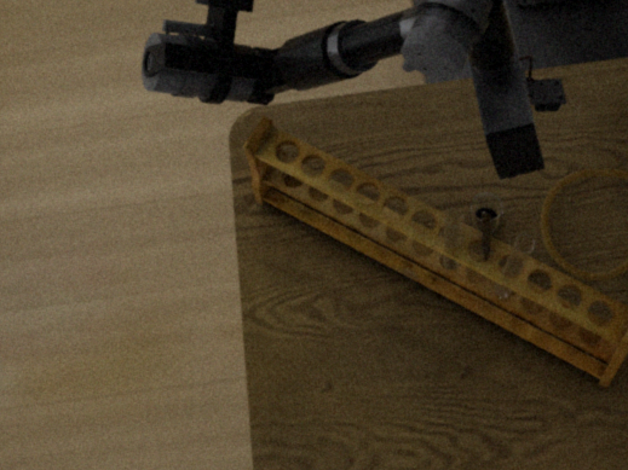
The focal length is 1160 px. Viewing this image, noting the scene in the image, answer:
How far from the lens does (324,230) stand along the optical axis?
143.0 cm

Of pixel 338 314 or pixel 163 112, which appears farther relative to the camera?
pixel 163 112

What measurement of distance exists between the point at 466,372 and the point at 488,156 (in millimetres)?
281

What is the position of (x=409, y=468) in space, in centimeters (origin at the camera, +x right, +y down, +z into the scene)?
(11.0, 27.0, 134.1)

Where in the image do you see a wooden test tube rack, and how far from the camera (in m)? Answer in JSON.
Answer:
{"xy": [586, 335], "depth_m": 1.350}

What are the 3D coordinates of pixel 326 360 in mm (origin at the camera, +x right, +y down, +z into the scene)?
(15, 151, 1397)

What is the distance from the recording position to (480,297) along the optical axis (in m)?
1.38

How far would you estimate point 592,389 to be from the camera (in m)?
1.35

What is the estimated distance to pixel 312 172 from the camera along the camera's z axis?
1.42 metres

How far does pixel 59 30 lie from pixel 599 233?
57.11 inches

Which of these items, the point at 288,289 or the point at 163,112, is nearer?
the point at 288,289

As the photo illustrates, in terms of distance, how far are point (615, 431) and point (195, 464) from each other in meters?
0.99

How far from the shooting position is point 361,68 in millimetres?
1050

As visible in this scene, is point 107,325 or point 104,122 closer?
point 107,325

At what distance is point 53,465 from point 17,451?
77 mm

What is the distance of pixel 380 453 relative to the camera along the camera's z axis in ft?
4.43

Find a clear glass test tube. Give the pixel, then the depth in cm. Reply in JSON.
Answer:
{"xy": [522, 251], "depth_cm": 121.0}

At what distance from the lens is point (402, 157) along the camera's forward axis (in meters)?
1.48

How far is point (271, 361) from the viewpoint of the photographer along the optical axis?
4.605 ft
